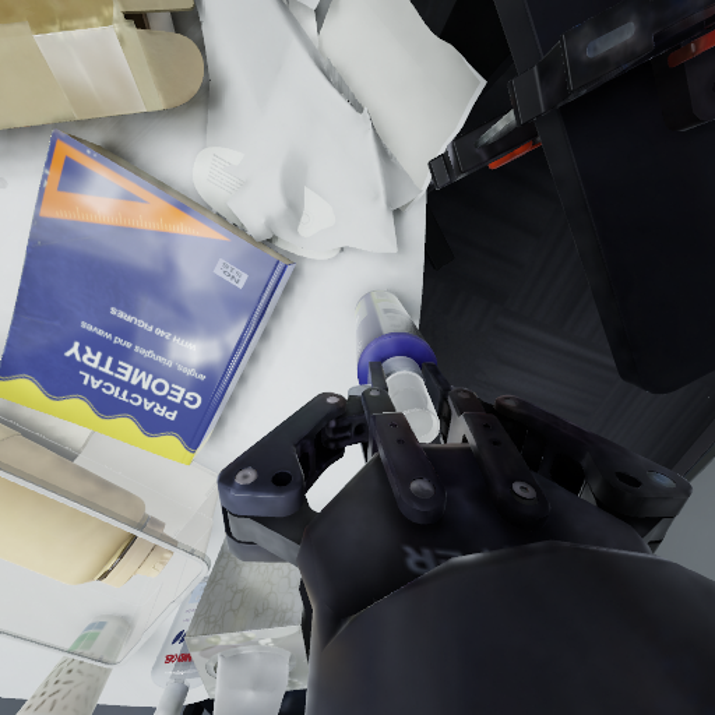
How far from the camera would you say the blue book at (150, 293) is?
A: 0.245 meters
B: 1.017 meters
C: 0.500 meters
A
I need to know if point (556, 461) is closer than 0.04 meters to the camera.
A: No
B: Yes
A
Distance, the blue bottle at (376, 335) to the crumpled plastic bag at (271, 90)?
A: 0.219 meters
B: 0.106 meters
C: 0.453 meters
A
Looking at this photo, is the crumpled plastic bag at (271, 90) farther from the camera than the blue bottle at (376, 335)?
A: Yes
B: No
A
nearer the camera? point (207, 596) or point (580, 194)
A: point (580, 194)
B: point (207, 596)
A
If I drew a straight line from point (254, 172) to the blue book at (150, 293), how long would it be?
A: 0.257 meters
B: 0.138 meters
B
is point (665, 374) behind point (76, 571) depth-wise
A: Yes
B: No
B
If I'm looking through this camera, how far away is point (254, 172)?
A: 0.508 meters
B: 1.042 meters
C: 0.121 meters
D: 0.247 meters
D
